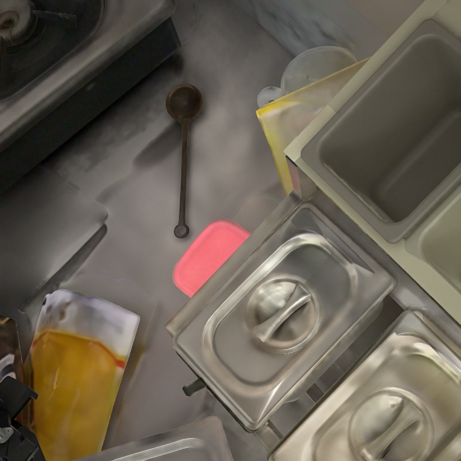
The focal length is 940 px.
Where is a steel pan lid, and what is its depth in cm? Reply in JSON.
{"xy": [292, 308], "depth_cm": 80.5}
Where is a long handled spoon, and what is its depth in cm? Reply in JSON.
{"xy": [189, 97], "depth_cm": 120.6}
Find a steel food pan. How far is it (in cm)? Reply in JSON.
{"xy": [303, 216], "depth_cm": 81.7}
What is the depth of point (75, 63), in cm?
112.1
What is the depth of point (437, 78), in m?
0.803
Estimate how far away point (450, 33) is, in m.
0.726
